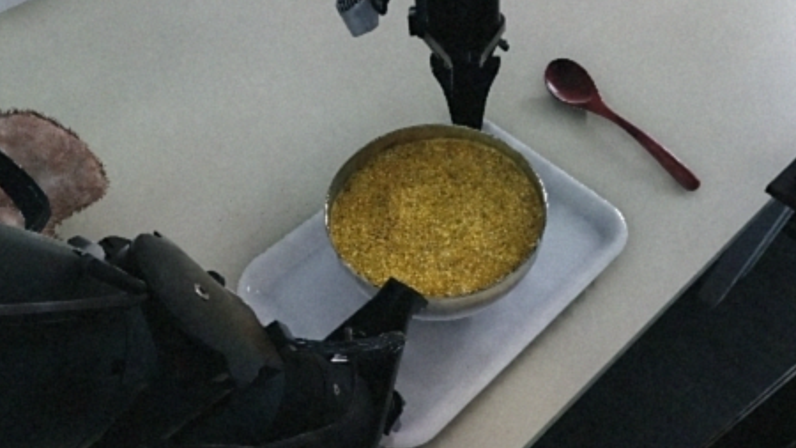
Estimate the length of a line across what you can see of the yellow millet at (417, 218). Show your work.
Real size ≈ 14.3 cm
Edge pixels: (332, 218), (541, 218)
Size in the image = 541 − 332 = 209 px
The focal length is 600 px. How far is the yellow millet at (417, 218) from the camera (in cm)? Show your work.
Distance from the camera = focal length × real size / size in the image = 600 × 14.3 / 209 = 41.1 cm
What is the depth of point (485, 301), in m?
0.381
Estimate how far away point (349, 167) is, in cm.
42.4
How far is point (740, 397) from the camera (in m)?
1.204
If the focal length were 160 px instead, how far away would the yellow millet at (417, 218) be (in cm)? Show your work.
Distance from the camera = focal length × real size / size in the image = 160 × 14.3 / 209 = 10.9 cm
